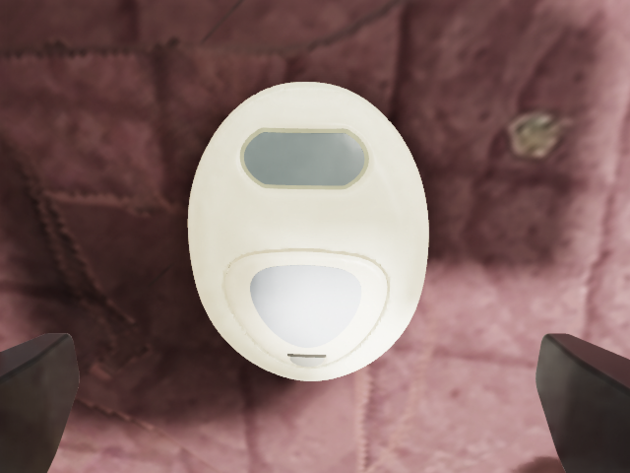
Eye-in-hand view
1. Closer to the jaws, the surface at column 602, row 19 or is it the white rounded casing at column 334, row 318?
white rounded casing
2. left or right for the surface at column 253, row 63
left
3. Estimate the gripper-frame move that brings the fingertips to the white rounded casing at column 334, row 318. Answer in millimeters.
right by 6, down by 19, forward by 38
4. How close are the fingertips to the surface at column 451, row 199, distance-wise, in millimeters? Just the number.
65
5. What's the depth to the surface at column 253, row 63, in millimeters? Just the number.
157
